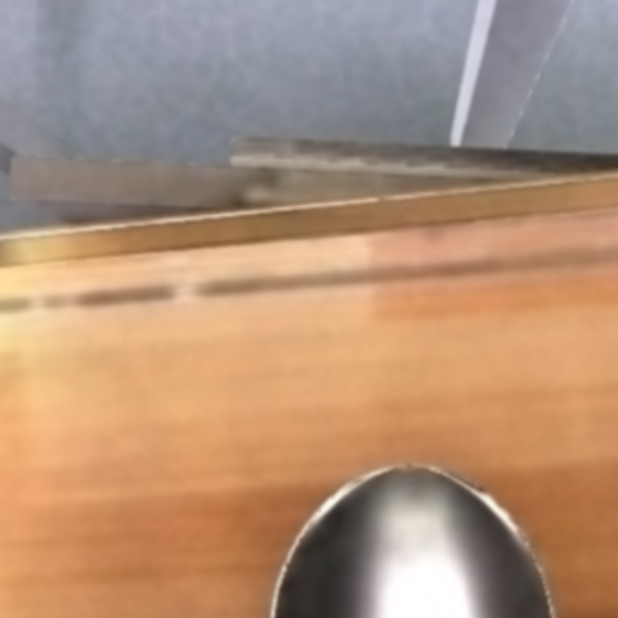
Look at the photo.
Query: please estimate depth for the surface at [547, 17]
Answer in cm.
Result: Somewhere near 38.9 cm.
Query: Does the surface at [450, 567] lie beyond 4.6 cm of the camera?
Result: Yep.
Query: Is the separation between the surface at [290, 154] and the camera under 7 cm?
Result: Nope.
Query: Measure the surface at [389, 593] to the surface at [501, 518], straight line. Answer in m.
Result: Approximately 0.016 m.
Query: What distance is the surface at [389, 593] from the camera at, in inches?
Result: Approximately 3.3 in.
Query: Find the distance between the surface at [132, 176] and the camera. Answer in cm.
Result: 17.0 cm.
